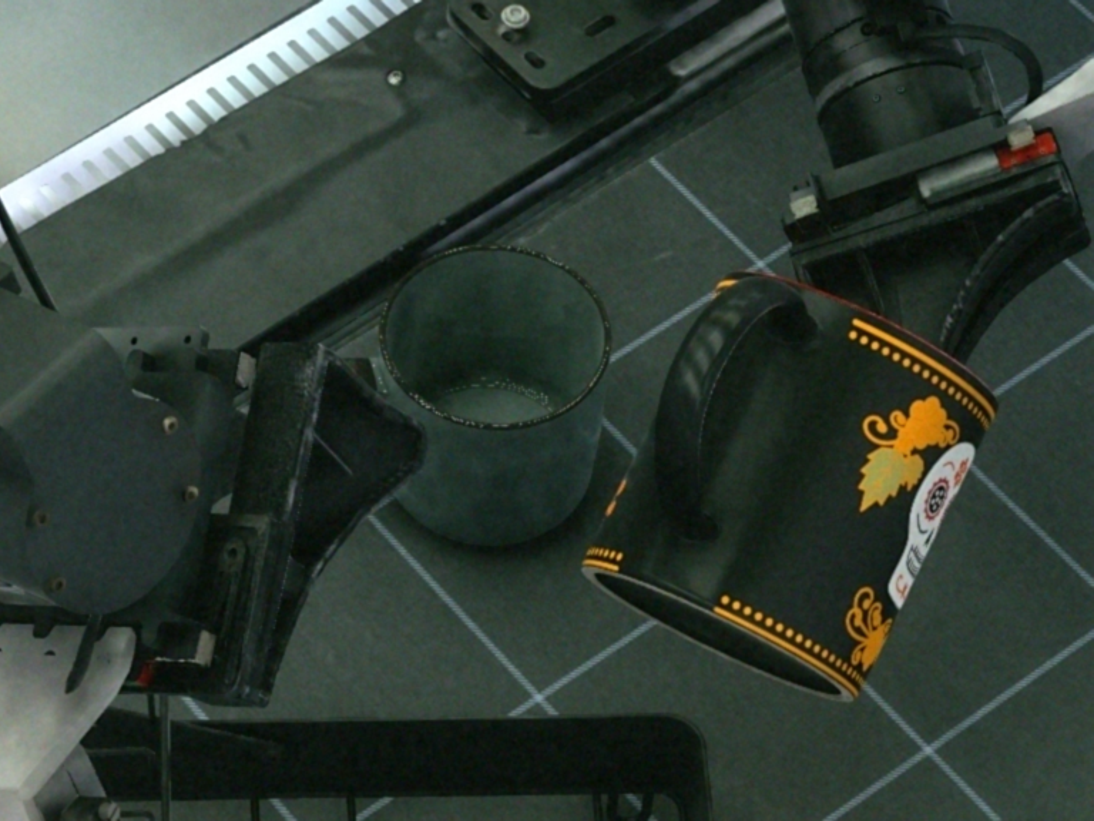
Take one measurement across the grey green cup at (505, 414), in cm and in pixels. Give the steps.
Actual size ≈ 11.7 cm
Opposite edges: (443, 252), (549, 529)
Apparent size = √((549 − 443)² + (529 − 252)²) = 297 px
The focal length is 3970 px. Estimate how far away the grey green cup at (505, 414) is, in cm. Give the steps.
Depth = focal length × actual size / apparent size = 3970 × 11.7 / 297 = 156.4 cm
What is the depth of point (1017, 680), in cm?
154.4
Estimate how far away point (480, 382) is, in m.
1.611
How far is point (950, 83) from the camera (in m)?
1.413
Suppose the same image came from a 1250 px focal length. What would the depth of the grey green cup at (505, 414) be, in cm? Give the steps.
Depth = focal length × actual size / apparent size = 1250 × 11.7 / 297 = 49.2 cm
